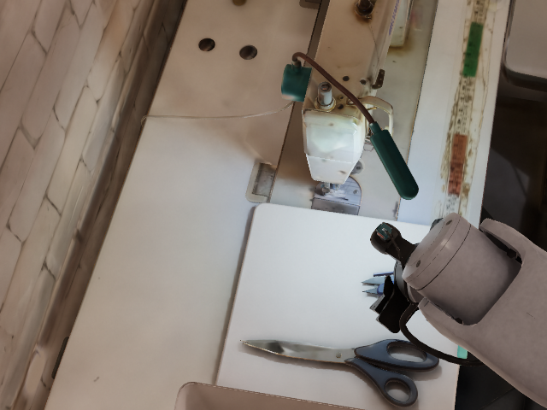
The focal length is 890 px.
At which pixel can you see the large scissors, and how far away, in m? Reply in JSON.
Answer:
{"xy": [376, 351], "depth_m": 1.107}

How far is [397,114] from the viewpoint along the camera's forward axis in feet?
4.27

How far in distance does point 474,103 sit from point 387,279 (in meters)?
0.45

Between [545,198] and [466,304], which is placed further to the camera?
[545,198]

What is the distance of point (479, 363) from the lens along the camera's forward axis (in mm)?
878

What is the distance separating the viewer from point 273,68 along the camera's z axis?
1.35 meters

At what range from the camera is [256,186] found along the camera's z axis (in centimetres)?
125.6

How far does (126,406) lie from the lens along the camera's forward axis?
3.679 ft

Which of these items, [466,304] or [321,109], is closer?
[466,304]

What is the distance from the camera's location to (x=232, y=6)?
1411 millimetres

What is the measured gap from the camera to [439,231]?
30.67 inches

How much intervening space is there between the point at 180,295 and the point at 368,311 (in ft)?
0.82

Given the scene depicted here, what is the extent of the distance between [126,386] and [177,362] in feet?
0.23

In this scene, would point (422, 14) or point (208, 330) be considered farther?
point (422, 14)

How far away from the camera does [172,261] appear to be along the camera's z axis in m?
1.21

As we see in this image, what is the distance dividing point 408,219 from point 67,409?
51.2cm

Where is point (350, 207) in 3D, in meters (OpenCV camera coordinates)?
(0.107, 0.004, 1.234)

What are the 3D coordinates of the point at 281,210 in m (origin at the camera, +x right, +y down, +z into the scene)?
(0.011, 0.008, 1.223)
